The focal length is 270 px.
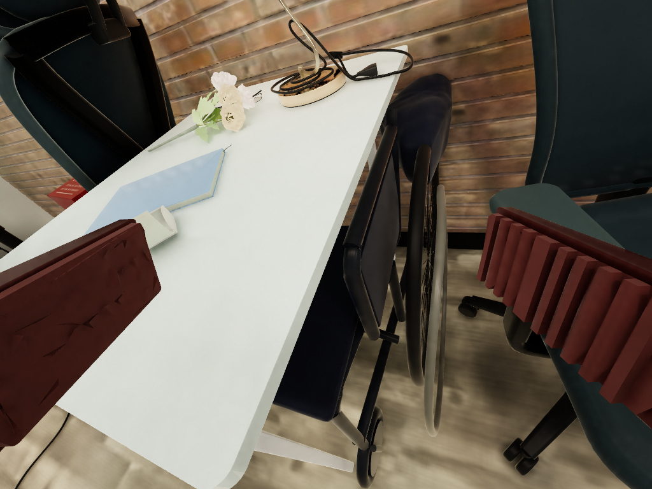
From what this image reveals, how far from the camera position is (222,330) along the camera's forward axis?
222 millimetres

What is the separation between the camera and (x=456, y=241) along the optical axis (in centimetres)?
106.0

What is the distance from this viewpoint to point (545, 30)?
0.39 meters

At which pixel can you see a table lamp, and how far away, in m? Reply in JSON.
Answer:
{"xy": [326, 79], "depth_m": 0.538}

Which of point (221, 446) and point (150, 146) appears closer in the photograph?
point (221, 446)

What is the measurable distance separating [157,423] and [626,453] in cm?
50.9

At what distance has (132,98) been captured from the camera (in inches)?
29.46

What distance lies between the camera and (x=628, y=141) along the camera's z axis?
470 millimetres

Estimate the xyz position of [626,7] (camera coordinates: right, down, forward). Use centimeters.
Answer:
(41.8, -33.1, 37.7)

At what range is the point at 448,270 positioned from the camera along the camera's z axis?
1.03 m

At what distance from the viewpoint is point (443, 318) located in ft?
2.76

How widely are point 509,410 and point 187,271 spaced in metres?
0.86

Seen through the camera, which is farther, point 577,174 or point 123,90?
point 123,90

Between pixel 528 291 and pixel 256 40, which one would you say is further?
pixel 256 40

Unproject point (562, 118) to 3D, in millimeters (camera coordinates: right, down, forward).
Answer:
(397, -211, 455)

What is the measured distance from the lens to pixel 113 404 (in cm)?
20.5

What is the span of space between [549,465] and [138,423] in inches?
34.08

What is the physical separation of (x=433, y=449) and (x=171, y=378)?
2.507 ft
